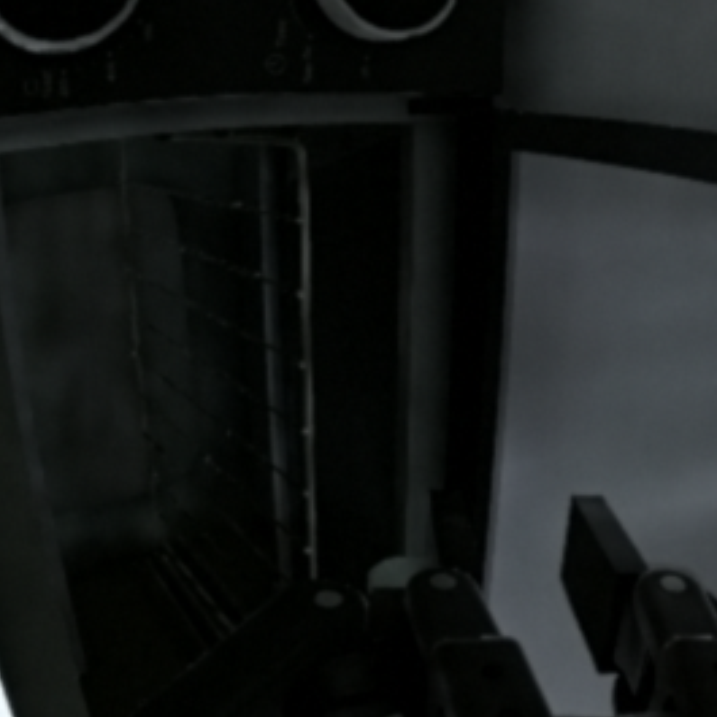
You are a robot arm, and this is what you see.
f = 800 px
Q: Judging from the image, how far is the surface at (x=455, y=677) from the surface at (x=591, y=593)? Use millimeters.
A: approximately 63 mm
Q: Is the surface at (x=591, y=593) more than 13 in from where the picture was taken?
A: no
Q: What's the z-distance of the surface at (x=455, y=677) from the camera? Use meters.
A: approximately 0.090 m
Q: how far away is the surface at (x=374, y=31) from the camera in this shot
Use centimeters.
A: approximately 20.9 cm
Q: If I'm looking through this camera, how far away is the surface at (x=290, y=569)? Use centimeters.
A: approximately 40.6 cm
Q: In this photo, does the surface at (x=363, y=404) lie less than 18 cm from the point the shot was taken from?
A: no
